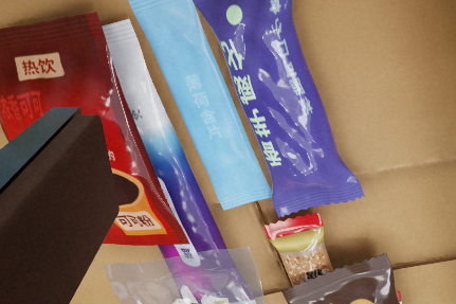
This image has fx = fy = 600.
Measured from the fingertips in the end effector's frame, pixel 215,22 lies 3.3 cm left, 1.3 cm down and 15.8 cm forward.
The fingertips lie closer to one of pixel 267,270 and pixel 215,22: pixel 215,22.
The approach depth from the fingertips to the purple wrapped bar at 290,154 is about 15.1 cm.
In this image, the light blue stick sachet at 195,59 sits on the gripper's left.
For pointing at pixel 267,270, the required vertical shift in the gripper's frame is down.
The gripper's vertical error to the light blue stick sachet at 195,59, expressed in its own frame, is 2.9 cm down.
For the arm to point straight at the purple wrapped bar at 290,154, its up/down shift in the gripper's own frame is 6.3 cm down.
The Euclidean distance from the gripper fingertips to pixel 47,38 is 19.3 cm.
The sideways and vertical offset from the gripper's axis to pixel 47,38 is 10.0 cm left and 2.0 cm down.
